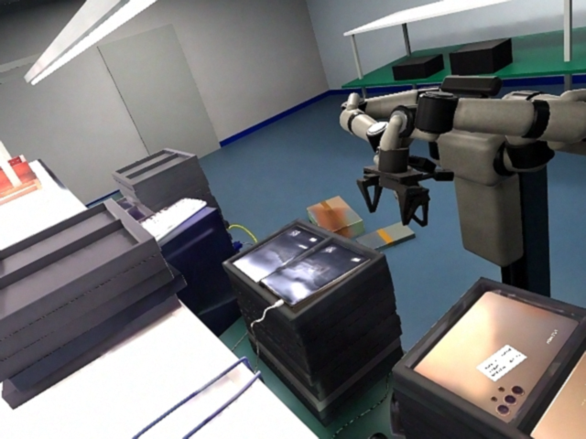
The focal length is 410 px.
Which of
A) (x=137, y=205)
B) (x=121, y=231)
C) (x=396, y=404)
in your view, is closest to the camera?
(x=121, y=231)

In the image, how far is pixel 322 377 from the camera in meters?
1.049

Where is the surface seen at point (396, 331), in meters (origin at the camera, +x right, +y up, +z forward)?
(0.288, -0.314, 1.160)

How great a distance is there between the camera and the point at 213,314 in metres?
1.527

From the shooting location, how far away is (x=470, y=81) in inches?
40.80

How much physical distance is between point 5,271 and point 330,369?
2.542 ft

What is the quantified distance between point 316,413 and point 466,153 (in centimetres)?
79.4

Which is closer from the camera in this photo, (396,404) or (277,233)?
(396,404)

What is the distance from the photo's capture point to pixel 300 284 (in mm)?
1060

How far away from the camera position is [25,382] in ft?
2.149

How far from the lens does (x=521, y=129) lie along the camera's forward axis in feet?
2.235

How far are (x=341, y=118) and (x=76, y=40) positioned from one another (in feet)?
2.818

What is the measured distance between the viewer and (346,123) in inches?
47.28

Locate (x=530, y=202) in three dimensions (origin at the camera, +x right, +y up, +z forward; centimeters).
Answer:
(69.4, 4.9, 121.1)

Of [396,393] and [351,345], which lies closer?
[396,393]

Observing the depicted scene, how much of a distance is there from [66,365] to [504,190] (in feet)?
3.540

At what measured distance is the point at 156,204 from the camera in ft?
5.863
